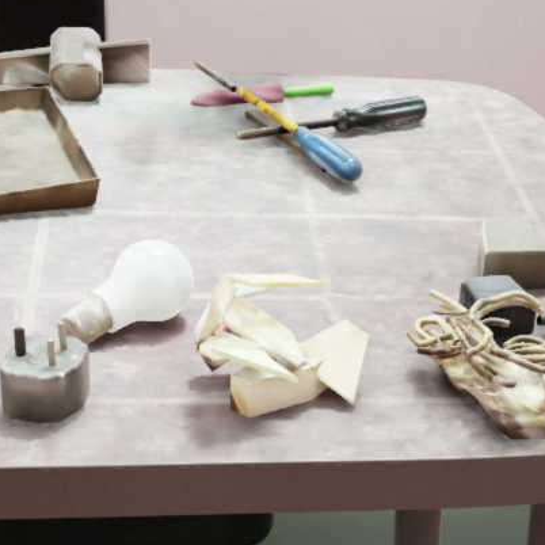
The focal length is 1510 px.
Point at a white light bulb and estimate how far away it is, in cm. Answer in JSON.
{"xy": [130, 293], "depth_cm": 102.1}
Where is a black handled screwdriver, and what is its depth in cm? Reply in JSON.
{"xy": [342, 122], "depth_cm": 139.5}
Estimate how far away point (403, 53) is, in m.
3.039
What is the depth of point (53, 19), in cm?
188.8
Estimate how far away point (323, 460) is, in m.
0.914
